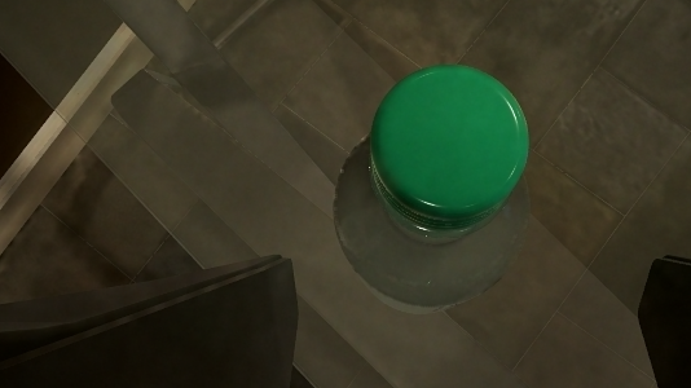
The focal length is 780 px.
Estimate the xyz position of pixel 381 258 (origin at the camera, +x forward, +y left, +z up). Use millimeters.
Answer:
(175, -8, -14)

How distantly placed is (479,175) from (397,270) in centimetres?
6.0

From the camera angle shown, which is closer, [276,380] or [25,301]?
[25,301]

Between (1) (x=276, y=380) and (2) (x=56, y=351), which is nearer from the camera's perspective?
(2) (x=56, y=351)

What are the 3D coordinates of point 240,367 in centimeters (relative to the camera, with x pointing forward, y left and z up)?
(7.4, 1.0, -1.6)

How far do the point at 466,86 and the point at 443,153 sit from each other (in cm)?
1.2

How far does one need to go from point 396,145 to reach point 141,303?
7.4cm

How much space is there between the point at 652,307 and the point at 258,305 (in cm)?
5.2

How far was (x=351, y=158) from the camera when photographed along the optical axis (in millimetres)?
185

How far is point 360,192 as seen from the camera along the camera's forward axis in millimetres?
177

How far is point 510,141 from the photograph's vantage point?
0.120 meters

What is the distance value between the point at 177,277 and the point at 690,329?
5.7cm

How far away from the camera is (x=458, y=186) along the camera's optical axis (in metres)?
0.119

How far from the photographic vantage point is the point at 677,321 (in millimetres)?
90

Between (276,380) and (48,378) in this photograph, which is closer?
(48,378)

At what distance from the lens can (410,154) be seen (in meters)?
0.121

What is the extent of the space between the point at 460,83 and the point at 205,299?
0.072m

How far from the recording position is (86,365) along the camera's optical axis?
41 millimetres

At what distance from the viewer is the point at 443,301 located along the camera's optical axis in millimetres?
181

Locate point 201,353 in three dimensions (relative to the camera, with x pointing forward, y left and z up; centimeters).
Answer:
(6.1, 1.1, -1.2)

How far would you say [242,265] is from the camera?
0.082 metres
